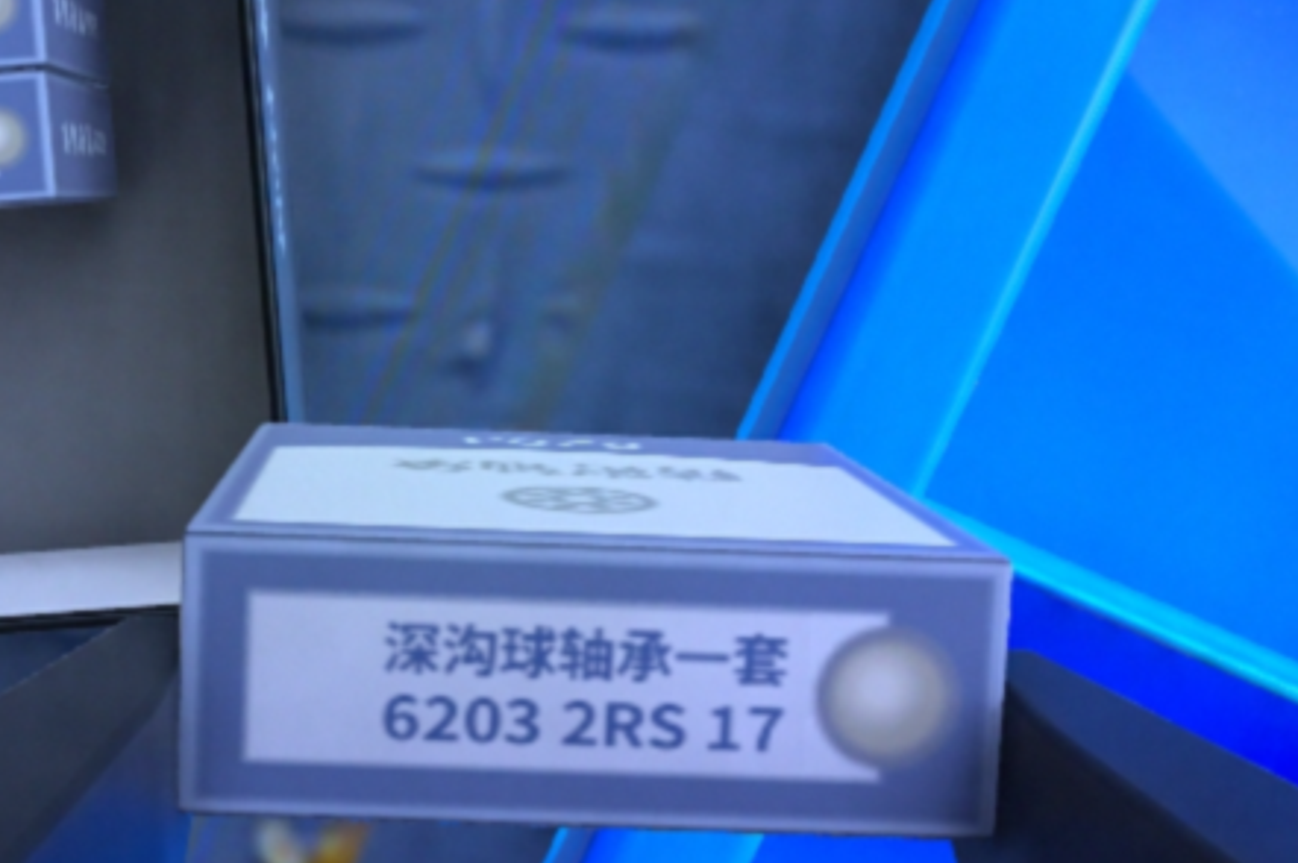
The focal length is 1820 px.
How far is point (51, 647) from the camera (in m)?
0.277
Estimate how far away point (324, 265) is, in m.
0.273
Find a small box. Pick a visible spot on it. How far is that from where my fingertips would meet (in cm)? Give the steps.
Where the fingertips would meet: pixel (541, 717), depth ~ 11.0 cm
Small box: pixel (671, 641), depth ~ 9.8 cm
Ahead = object depth - fingertip depth = 9.8 - 11.0 = -1.2 cm
Right of the fingertips ~ 0.6 cm
Down from the fingertips ~ -0.6 cm
Total distance = sqrt(ahead**2 + right**2 + down**2) = sqrt((-1.2)**2 + 0.6**2 + (-0.6)**2) = 1.5 cm
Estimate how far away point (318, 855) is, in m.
0.280
